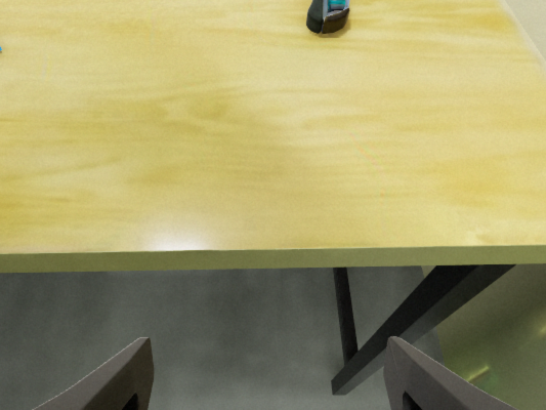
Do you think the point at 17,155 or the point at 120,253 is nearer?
the point at 120,253

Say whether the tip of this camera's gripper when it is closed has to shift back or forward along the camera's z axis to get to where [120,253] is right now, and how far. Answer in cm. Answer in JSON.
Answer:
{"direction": "forward", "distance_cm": 10.2}

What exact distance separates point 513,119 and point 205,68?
0.748 ft

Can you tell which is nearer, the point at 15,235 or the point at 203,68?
the point at 15,235

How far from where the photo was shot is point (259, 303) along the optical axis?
0.96 metres

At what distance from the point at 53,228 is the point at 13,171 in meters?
0.06

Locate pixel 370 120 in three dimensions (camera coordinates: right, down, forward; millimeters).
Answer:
(68, -59, 279)

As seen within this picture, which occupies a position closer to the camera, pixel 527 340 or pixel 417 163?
pixel 417 163

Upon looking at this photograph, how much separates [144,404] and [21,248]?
0.15 m

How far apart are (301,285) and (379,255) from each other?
30.76 inches

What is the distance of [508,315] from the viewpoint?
1.199ft

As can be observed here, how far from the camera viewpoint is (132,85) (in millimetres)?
290

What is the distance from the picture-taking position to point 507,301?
367 mm

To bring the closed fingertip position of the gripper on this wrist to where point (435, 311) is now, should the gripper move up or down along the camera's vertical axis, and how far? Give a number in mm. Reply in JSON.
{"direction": "down", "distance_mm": 61}

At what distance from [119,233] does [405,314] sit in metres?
0.34

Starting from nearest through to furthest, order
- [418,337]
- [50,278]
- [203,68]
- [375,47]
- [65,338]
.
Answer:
[203,68] → [375,47] → [418,337] → [65,338] → [50,278]

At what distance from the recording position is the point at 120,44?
316 mm

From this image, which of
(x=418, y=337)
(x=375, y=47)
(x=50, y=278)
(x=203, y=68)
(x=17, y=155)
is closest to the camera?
(x=17, y=155)

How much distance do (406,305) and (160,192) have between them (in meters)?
0.32

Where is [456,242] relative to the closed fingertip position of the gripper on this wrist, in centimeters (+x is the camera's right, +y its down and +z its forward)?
(10.5, -2.2, 11.3)

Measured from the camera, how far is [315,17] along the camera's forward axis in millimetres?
321

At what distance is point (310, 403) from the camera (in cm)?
84.7

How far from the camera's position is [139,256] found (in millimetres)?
220

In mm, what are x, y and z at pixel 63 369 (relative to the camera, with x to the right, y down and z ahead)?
(-468, 366, 859)

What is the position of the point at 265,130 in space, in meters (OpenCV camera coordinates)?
(-0.005, -0.051, 0.269)

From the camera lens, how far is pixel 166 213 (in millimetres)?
230

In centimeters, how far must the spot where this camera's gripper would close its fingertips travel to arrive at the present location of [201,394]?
83.2
